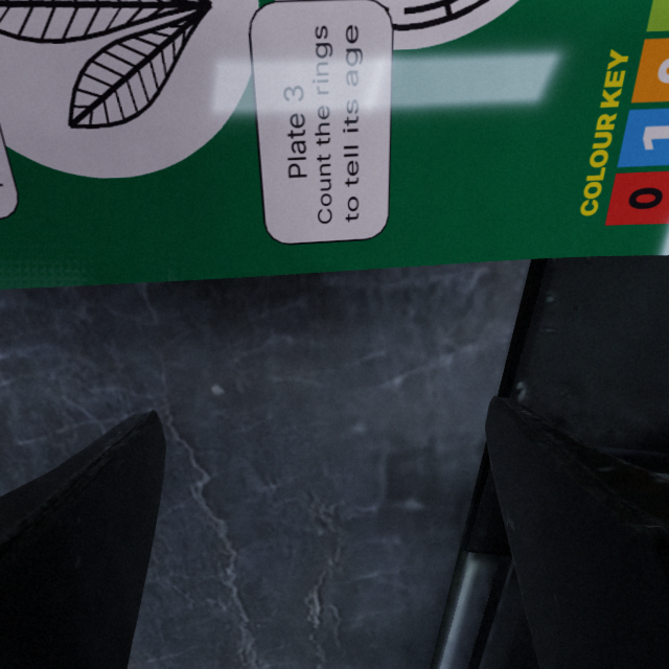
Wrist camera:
Operator: How much more distant from the viewpoint is the spot at pixel (642, 437) than the spot at pixel (434, 253)?
Robot: 7.3 centimetres
Operator: Need depth of the spot at pixel (622, 248) from the camera.
Robot: 12.0 centimetres
Operator: The spot at pixel (77, 320): how much farther than the spot at pixel (516, 488)?
Robot: 4.5 centimetres
Operator: closest to cam between the spot at pixel (363, 600) and the spot at pixel (303, 408)?
Robot: the spot at pixel (303, 408)
